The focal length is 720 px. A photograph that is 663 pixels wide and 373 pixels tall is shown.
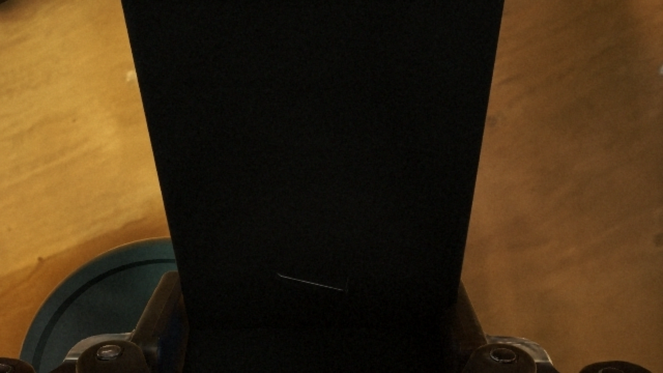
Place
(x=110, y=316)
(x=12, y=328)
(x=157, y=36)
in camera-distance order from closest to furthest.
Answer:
(x=157, y=36) → (x=110, y=316) → (x=12, y=328)

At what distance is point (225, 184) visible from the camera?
0.443ft

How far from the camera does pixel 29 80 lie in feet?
0.86

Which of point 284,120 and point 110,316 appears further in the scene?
point 110,316

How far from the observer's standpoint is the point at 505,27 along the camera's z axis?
0.827 ft

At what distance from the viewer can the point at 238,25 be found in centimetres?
11.4

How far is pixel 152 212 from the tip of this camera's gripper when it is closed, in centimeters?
10.4

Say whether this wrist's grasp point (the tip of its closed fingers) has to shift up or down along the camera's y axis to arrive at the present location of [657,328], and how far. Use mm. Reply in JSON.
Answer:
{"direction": "down", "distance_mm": 23}

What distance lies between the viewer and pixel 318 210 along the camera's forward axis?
0.457 feet

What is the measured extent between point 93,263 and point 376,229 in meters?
0.13

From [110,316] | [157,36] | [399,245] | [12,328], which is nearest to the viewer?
[157,36]

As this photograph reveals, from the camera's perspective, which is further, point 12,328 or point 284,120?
point 12,328

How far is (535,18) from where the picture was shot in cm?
25.1

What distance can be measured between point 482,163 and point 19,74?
0.563 ft

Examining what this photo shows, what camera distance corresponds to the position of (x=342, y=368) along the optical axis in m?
0.15

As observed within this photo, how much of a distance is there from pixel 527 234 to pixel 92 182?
16.0 cm

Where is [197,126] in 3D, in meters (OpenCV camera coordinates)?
(-0.024, -0.010, 0.127)

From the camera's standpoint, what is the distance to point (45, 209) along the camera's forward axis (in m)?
0.27

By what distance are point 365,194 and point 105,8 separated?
165 millimetres

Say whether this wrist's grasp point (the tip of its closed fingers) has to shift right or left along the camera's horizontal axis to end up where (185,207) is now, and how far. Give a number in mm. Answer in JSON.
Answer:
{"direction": "left", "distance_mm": 24}

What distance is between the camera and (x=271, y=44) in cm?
11.6

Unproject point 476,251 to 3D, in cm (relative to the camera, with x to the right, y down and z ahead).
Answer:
(5.2, 2.3, 25.8)

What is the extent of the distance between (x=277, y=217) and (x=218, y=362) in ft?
0.12

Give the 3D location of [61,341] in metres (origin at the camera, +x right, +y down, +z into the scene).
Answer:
(-0.093, 0.054, 0.249)

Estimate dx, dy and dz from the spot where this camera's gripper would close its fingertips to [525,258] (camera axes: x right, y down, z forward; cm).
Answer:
(7.4, -0.2, 7.5)

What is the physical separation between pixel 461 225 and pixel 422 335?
0.03 metres

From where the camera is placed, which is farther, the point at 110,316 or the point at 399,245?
the point at 110,316
